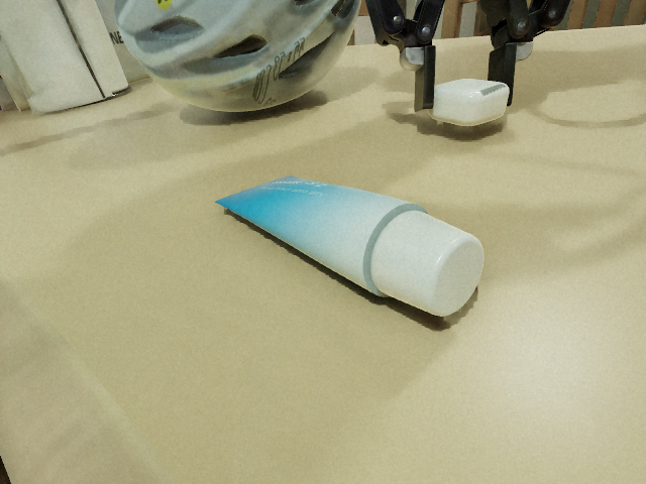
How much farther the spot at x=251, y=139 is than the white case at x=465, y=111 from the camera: 3.3in.
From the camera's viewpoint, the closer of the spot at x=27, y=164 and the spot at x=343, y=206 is the spot at x=343, y=206.
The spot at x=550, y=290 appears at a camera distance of 4.3in.
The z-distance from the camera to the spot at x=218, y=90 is 12.0in.
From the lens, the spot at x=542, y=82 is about 12.2in away.
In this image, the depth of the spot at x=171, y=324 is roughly 4.8in.
